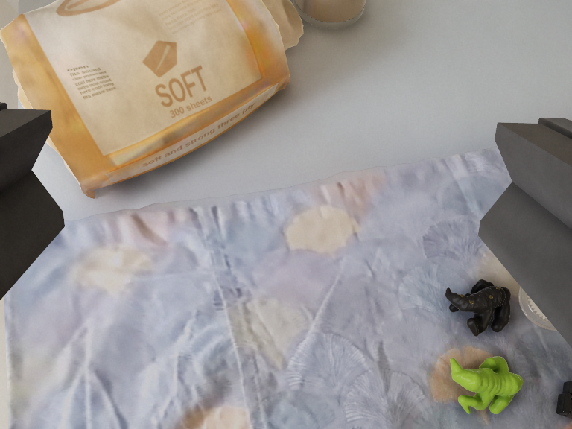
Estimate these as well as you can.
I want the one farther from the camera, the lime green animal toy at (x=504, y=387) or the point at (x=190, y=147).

the point at (x=190, y=147)

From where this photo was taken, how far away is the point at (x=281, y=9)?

about 53 centimetres

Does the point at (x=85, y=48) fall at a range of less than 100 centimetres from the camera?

yes

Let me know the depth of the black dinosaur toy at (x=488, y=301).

about 40 centimetres

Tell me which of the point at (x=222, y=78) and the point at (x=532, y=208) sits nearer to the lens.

the point at (x=532, y=208)

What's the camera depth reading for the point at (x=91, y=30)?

about 43 centimetres

